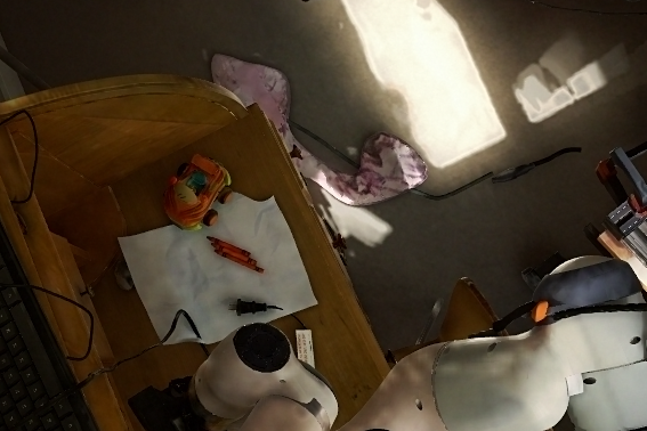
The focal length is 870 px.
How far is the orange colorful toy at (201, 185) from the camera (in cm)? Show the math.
Actual size: about 12.9 cm
Endpoints: (177, 226), (216, 161)
Size in the image = sqrt((216 - 177)^2 + (226 - 161)^2) = 76 px
Depth = focal length * actual size / size in the image = 870 * 12.9 / 76 = 147.7 cm
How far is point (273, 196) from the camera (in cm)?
143.6
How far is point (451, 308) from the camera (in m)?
1.466
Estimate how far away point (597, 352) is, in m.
0.856
